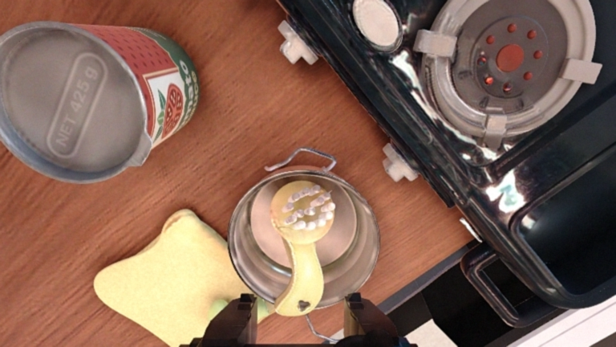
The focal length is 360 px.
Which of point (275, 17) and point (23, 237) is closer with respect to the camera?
point (275, 17)

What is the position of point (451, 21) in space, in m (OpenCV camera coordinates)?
(0.066, -0.070, 0.166)

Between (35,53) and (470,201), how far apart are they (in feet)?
0.72

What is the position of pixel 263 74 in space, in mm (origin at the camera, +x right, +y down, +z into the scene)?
(-27, -61, 220)

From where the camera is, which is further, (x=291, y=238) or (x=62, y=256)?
(x=62, y=256)

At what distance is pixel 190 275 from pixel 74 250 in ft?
0.29

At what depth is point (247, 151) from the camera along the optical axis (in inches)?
9.33

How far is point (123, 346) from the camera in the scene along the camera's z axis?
0.30 metres

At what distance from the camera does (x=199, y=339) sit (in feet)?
0.50

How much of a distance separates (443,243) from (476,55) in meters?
0.14

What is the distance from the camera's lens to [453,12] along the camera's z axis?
0.16m

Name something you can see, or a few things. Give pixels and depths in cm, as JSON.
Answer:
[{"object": "yellow brush", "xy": [307, 200], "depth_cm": 23.1}, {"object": "red tomato can", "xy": [133, 77], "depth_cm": 14.2}]

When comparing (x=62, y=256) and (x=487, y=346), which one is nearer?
(x=62, y=256)

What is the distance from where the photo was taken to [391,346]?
13.3 cm

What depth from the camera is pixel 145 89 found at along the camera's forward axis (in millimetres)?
148

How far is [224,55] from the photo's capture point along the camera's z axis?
0.22 metres

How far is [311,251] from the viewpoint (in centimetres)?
22.7

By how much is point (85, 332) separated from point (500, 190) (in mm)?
324
